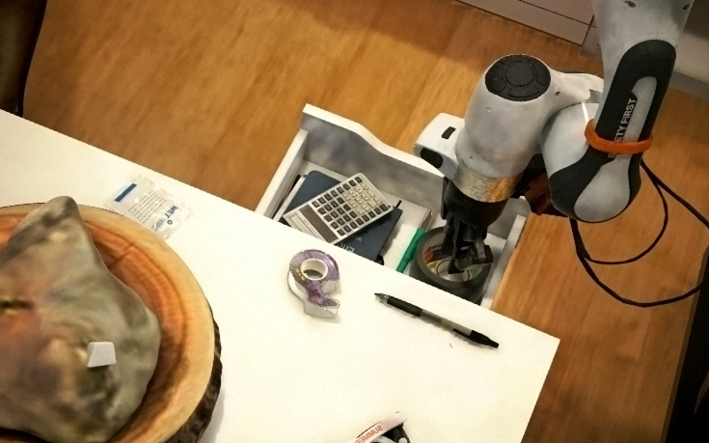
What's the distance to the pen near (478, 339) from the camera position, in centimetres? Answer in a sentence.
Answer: I'd say 175 cm.
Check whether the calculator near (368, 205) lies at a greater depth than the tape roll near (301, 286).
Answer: yes
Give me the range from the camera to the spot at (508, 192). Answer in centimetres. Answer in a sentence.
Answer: It's roughly 191 cm from the lens.
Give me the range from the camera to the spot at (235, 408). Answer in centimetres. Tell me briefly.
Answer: Somewhere near 166 cm.
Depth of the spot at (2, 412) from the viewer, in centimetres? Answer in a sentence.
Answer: The camera is 152 cm from the spot at (2, 412).
